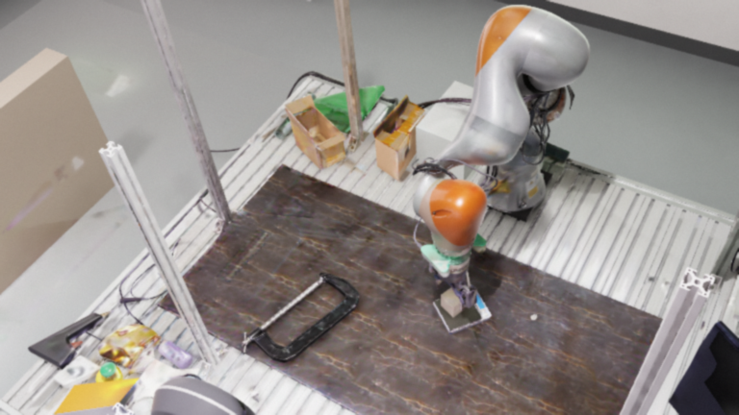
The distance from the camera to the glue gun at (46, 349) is 1.9 m.
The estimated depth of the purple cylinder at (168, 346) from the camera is 1.9 m.
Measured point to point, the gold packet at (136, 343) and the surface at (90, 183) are 1.5 m apart.
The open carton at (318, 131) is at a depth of 2.4 m.
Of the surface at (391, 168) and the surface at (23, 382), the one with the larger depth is the surface at (391, 168).
